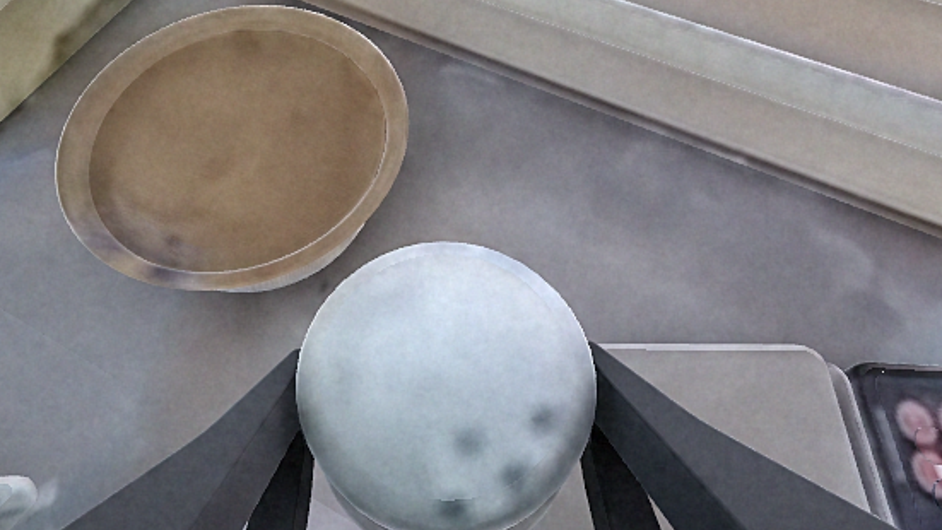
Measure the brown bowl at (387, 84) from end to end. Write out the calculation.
Real span: about 15.2 cm
Opposite edges: (58, 148), (406, 148)
Span in the image = 406 - 58 = 348 px
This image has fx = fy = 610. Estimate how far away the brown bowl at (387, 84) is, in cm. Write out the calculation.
Depth = focal length * real span / span in the image = 610 * 15.2 / 348 = 26.6 cm
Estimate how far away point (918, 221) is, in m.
0.281
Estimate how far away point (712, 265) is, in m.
0.288
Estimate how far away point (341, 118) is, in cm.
28.4
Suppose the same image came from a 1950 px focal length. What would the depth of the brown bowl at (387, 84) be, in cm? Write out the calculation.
Depth = focal length * real span / span in the image = 1950 * 15.2 / 348 = 85.2 cm
